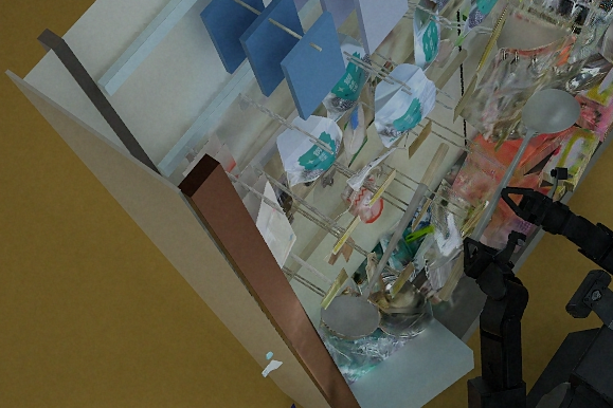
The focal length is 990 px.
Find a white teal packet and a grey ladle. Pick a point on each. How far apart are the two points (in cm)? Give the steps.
White teal packet: pixel (388, 123), depth ≈ 177.2 cm
Grey ladle: pixel (358, 323), depth ≈ 209.4 cm
Difference in the image plane ≈ 40.6 cm
Depth difference = 209.4 − 177.2 = 32.2 cm
Distance = √(difference in the image plane² + depth difference²) = √(40.6² + 32.2²) = 51.8 cm
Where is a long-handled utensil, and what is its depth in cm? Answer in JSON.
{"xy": [552, 109], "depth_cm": 208.5}
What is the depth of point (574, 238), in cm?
210.2
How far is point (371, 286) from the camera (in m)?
2.114
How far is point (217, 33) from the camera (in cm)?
154.7
